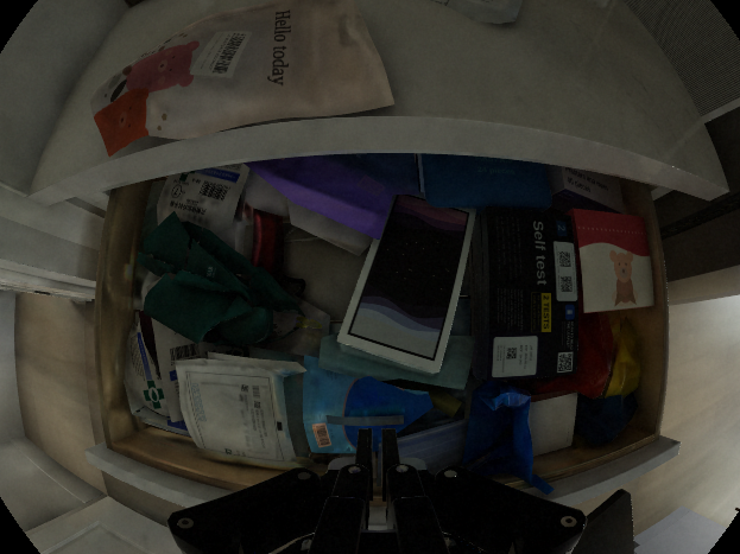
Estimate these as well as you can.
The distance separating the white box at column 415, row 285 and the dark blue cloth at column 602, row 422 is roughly 29.5 centimeters.
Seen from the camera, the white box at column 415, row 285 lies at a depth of 27.8 centimeters.
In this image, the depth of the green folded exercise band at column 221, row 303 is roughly 28.6 centimeters.
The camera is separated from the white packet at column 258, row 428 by 26.9 centimeters.
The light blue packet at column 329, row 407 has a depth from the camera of 27.1 centimeters.
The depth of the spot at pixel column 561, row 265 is 27.2 centimeters.
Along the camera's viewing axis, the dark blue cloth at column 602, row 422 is 25.6 centimeters out.
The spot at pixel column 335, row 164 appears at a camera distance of 29.1 centimeters.
